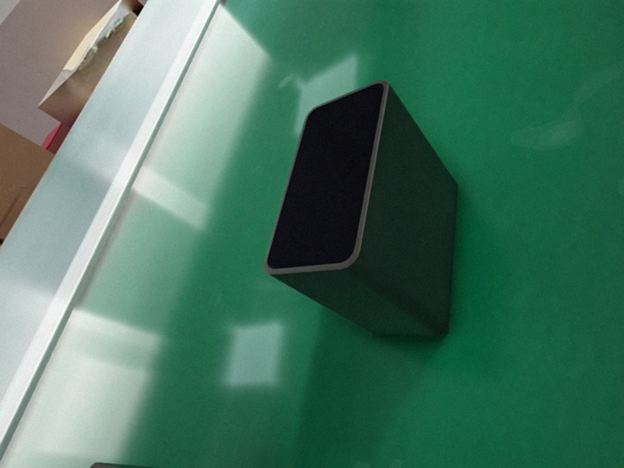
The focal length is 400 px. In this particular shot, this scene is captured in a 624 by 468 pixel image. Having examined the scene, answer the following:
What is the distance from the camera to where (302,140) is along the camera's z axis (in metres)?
0.117

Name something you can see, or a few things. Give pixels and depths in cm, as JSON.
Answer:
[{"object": "black housing", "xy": [388, 250], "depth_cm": 9.2}]

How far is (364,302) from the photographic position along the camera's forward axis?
3.97 inches

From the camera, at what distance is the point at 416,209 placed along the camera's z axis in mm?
107

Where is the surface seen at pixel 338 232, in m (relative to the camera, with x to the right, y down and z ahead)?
(0.008, 0.000, 0.125)

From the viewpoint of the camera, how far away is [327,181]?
0.406 feet

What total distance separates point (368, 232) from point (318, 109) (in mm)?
50

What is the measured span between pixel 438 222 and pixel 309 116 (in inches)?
1.95

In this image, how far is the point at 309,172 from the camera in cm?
11.7

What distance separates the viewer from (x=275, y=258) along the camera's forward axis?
0.102 m

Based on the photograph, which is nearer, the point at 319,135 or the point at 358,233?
the point at 358,233

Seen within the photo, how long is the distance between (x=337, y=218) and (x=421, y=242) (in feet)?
0.096

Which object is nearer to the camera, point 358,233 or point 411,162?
point 358,233

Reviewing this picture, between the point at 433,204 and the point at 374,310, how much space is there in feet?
0.118

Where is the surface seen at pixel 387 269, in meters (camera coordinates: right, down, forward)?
(0.017, 0.008, 0.091)

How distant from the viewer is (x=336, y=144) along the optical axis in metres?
0.129

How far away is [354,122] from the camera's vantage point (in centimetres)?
12.1
